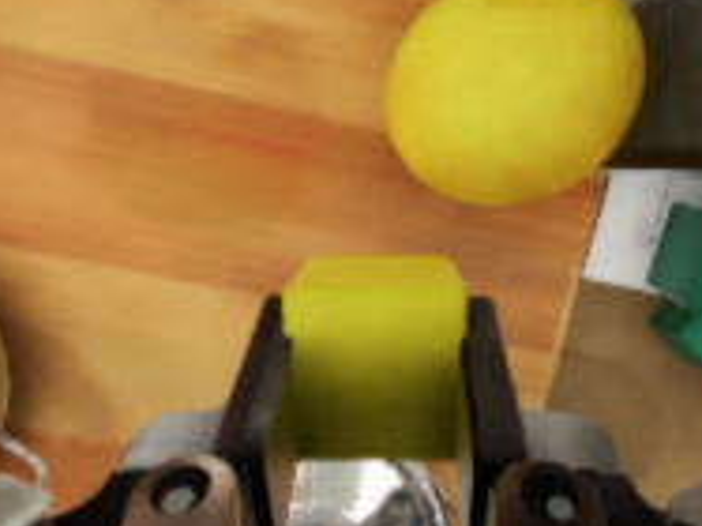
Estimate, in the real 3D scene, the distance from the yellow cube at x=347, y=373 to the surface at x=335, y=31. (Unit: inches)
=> Taking depth into account, the yellow cube at x=347, y=373 and the surface at x=335, y=31 are 4.8 in apart.
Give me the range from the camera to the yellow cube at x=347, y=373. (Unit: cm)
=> The yellow cube at x=347, y=373 appears at a camera distance of 9.4 cm.
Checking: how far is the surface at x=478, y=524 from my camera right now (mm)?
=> In this image, the depth of the surface at x=478, y=524 is roughly 78 mm.
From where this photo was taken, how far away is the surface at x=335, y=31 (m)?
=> The surface at x=335, y=31 sits 0.178 m from the camera.
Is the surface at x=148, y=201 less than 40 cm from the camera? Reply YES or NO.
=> YES
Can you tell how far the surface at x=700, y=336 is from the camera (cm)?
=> Relative to the camera, the surface at x=700, y=336 sits at a depth of 26.5 cm.
